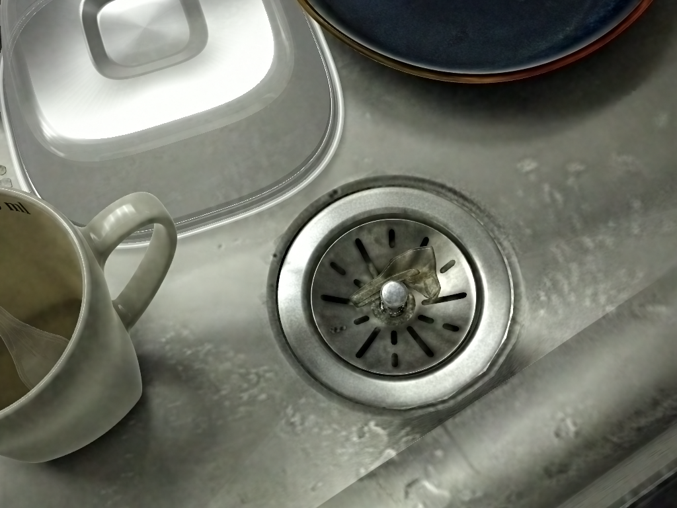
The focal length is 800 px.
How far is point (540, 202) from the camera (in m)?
0.40
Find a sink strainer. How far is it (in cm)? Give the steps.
Position in the image: (403, 289)
Edges: (310, 297), (477, 297)
Size in the image = 477 - 310 = 167 px
Physical size ≈ 8.3 cm
Distance = focal length · physical size / size in the image = 800 · 8.3 / 167 = 39.8 cm
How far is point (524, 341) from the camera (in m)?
0.38
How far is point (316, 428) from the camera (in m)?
0.36
